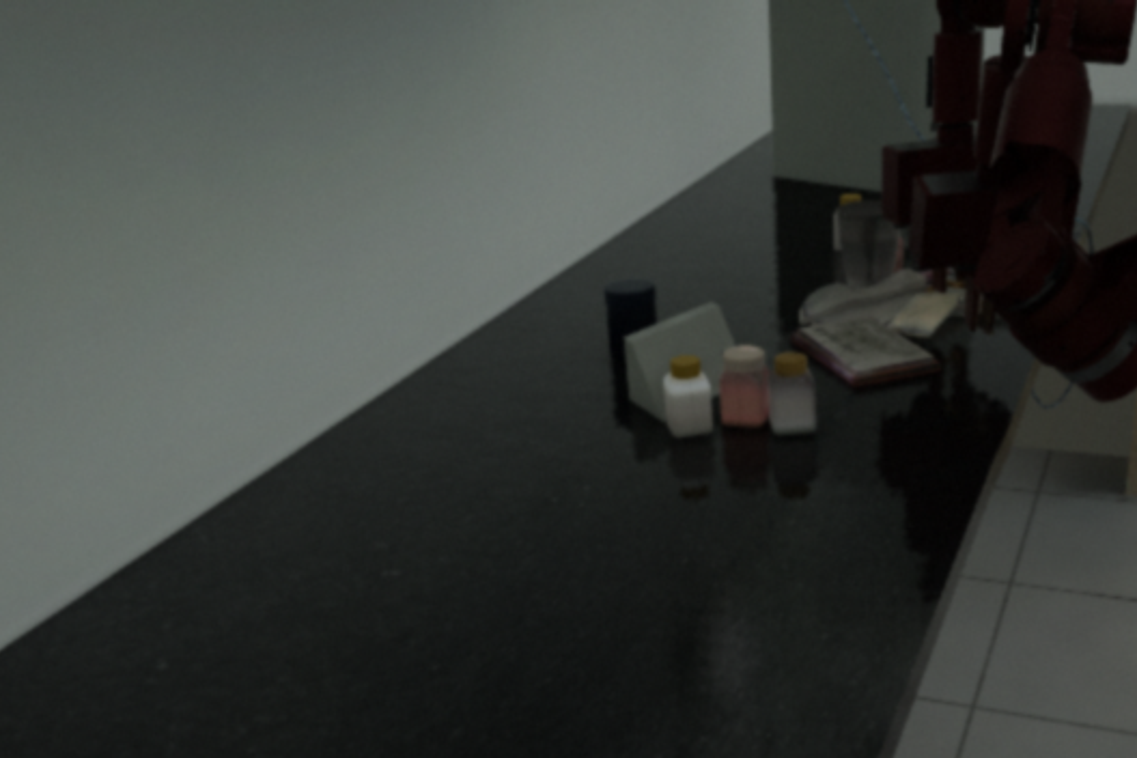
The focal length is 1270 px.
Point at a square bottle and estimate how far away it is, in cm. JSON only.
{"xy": [679, 416], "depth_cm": 113.1}
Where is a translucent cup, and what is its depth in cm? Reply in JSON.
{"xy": [875, 263], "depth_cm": 142.9}
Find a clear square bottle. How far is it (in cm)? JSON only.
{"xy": [793, 392], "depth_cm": 111.1}
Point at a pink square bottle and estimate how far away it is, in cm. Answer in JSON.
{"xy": [741, 397], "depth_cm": 113.8}
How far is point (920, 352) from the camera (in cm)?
125.6
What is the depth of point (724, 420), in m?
1.155
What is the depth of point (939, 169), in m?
1.277
